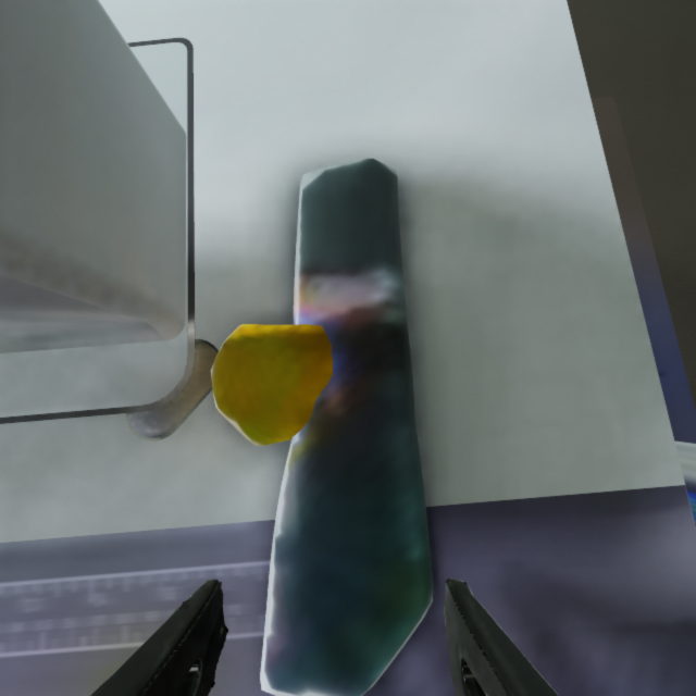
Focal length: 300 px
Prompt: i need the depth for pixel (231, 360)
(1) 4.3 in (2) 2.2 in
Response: (1)

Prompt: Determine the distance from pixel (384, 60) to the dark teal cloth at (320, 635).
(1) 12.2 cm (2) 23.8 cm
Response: (2)

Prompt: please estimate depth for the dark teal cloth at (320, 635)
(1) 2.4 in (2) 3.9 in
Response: (2)

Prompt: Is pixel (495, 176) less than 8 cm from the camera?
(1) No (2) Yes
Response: (1)

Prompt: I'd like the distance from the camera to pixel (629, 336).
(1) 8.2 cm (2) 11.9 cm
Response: (2)

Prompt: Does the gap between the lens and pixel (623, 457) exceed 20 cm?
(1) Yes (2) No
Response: (2)

